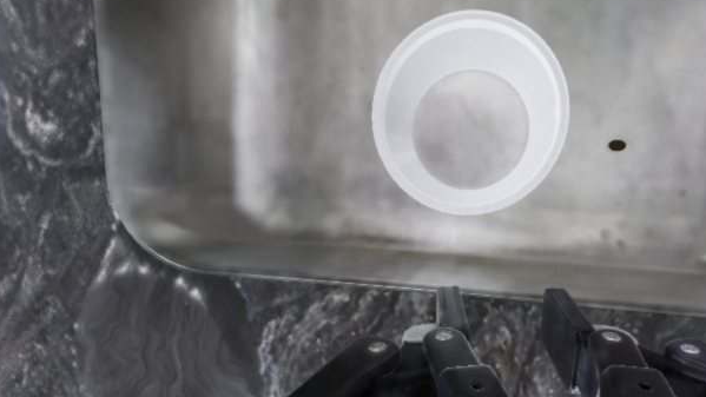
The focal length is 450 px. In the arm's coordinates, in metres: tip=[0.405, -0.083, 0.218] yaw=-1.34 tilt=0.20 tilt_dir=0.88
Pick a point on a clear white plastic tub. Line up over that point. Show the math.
Clear white plastic tub: pixel (489, 47)
Going straight down, the gripper lands at: (487, 247)
Gap right in the picture: about -0.005 m
Gap up in the picture: about 0.134 m
Picture right, in the arm's axes = (cos(yaw), sin(yaw)) = (cos(-1.34), sin(-1.34)) = (0.229, -0.973)
Picture up, in the arm's axes = (-sin(yaw), cos(yaw)) = (0.973, 0.229)
Move = gap right * picture right + gap up * picture up = -0.005 * (0.229, -0.973) + 0.134 * (0.973, 0.229) = (0.129, 0.036) m
Target = tip + move = (0.405, -0.083) + (0.129, 0.036) = (0.534, -0.047) m
Length of the move = sqrt(0.129^2 + 0.036^2) = 0.134 m
Lined up before the move (within 0.02 m)? 0.134 >= 0.02, so no
